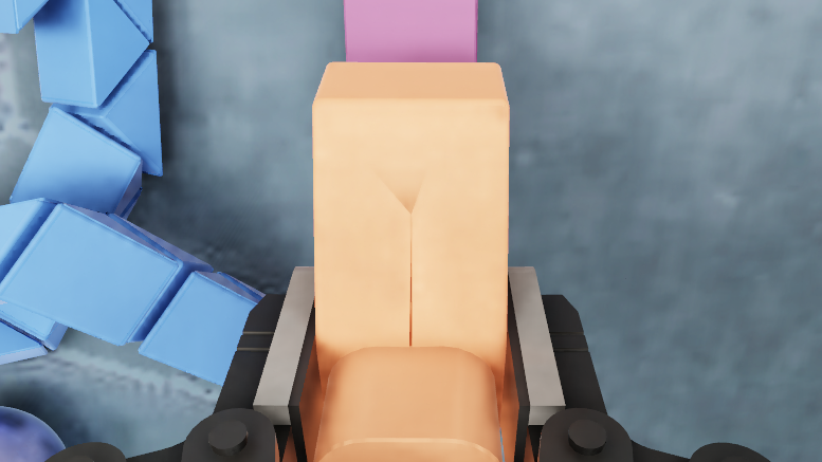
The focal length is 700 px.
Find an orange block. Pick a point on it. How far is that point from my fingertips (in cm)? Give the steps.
Where the fingertips would meet: pixel (414, 325), depth ≈ 13.1 cm
Orange block: pixel (411, 192), depth ≈ 11.0 cm
Forward = object depth − fingertip depth = 11.0 − 13.1 = -2.1 cm
Right of the fingertips ≈ 0.0 cm
Down from the fingertips ≈ -2.3 cm
Straight-line distance = √(forward² + right² + down²) = √((-2.1)² + 0.0² + (-2.3)²) = 3.1 cm
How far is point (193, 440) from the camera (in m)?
0.09
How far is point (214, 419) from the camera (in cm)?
9.6
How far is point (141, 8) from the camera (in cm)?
17.0
